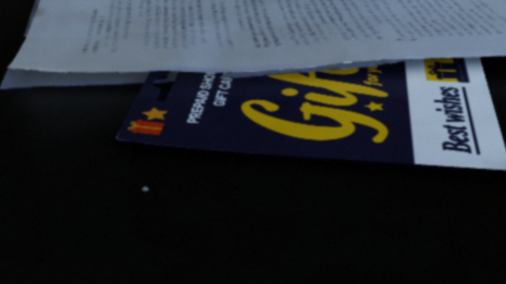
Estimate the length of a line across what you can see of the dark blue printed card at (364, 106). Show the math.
True size ≈ 13.5 cm
Edge pixels: (139, 91), (495, 115)
Apparent size = √((495 - 139)² + (115 - 91)²) = 357 px
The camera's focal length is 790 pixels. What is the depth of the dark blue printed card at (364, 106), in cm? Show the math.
Distance from the camera = focal length · true size / apparent size = 790 · 13.5 / 357 = 29.9 cm
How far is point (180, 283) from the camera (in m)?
0.222
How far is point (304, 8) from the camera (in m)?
0.385
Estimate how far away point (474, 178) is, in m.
0.261
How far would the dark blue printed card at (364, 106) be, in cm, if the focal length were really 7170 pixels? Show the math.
Distance from the camera = focal length · true size / apparent size = 7170 · 13.5 / 357 = 271.1 cm
